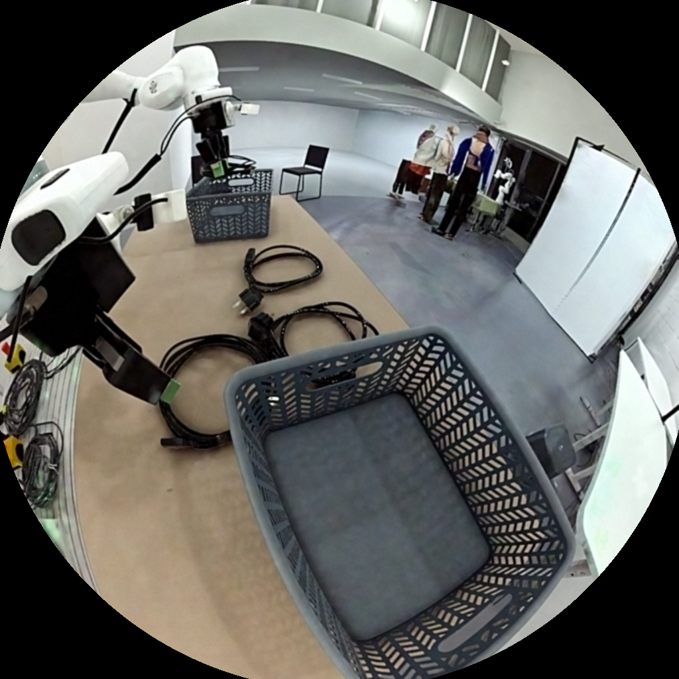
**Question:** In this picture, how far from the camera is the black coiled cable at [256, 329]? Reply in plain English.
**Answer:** About 325 mm from the camera.

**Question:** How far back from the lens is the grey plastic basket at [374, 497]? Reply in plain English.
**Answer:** It's about 231 mm away.

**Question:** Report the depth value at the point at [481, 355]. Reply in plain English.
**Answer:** Around 1710 mm.

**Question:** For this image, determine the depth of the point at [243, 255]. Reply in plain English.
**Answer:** It's 501 mm away.

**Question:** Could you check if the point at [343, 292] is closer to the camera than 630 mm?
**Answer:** yes

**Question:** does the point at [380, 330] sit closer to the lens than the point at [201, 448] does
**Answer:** no

